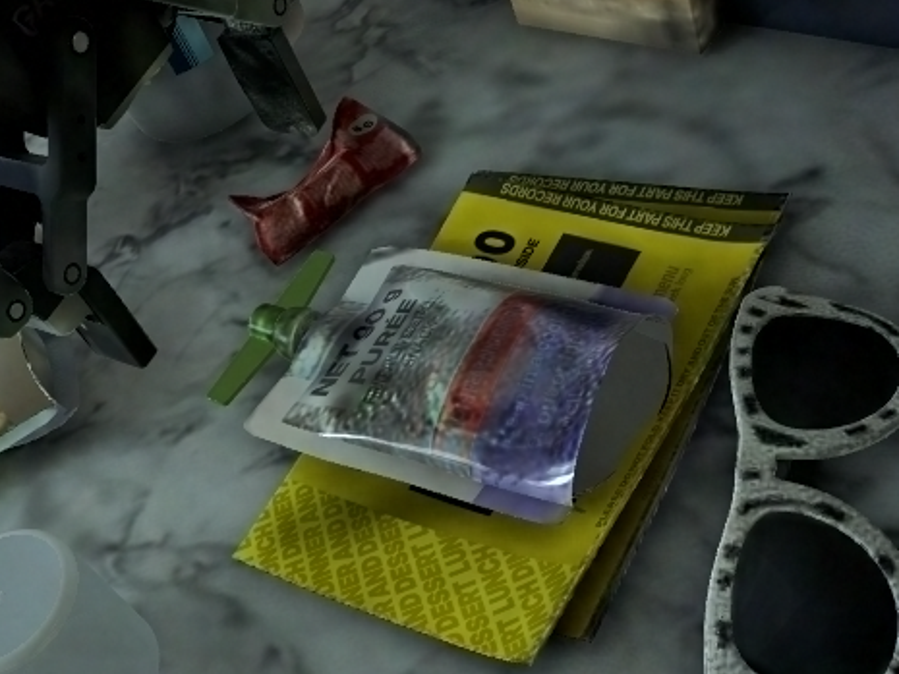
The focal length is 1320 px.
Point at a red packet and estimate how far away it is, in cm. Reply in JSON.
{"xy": [383, 155], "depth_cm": 45.9}
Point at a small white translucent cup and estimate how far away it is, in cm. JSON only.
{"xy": [57, 642], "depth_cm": 33.3}
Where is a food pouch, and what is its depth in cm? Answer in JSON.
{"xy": [393, 400], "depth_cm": 36.7}
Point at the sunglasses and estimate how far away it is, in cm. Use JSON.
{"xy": [785, 624], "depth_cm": 29.0}
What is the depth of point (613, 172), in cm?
41.7
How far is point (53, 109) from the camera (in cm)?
31.6
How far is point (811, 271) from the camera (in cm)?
36.4
